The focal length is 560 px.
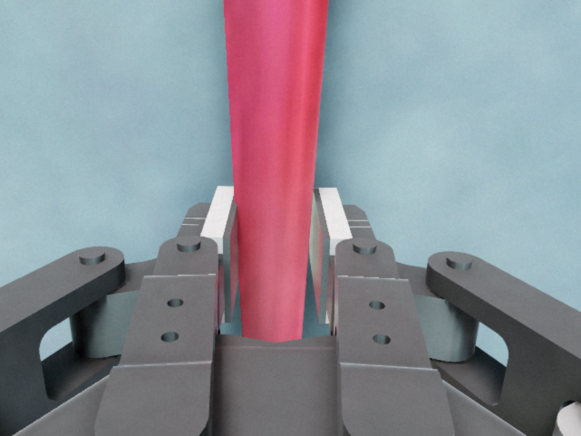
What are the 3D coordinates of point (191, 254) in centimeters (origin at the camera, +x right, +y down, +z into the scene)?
(-2.0, 0.7, 11.3)

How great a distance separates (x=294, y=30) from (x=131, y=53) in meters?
0.055

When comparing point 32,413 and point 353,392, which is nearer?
point 353,392

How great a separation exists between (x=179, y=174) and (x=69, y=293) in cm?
7.7

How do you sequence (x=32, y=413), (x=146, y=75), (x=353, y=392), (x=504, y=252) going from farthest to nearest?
(x=504, y=252) → (x=146, y=75) → (x=32, y=413) → (x=353, y=392)

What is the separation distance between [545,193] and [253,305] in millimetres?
98

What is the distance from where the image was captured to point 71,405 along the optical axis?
0.074 meters

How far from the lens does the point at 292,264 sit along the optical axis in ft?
0.484

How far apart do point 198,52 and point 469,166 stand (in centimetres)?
8.8

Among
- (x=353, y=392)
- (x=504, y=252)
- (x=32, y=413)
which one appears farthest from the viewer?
(x=504, y=252)

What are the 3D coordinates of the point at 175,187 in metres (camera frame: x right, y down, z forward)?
(-0.035, -0.009, 0.172)

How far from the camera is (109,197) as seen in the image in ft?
0.566

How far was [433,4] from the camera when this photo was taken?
0.503 feet

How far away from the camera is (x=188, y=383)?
0.065 m

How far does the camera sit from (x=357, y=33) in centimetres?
15.6

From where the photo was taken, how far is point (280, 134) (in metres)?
0.135

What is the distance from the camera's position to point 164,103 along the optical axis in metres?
0.162

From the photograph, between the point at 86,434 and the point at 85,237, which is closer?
the point at 86,434

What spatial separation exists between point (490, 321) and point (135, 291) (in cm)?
6.6

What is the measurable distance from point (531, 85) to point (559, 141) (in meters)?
0.020

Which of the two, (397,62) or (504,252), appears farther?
(504,252)

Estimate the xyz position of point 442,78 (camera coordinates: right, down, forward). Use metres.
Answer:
(0.044, -0.040, 0.161)

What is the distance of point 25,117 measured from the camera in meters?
0.162
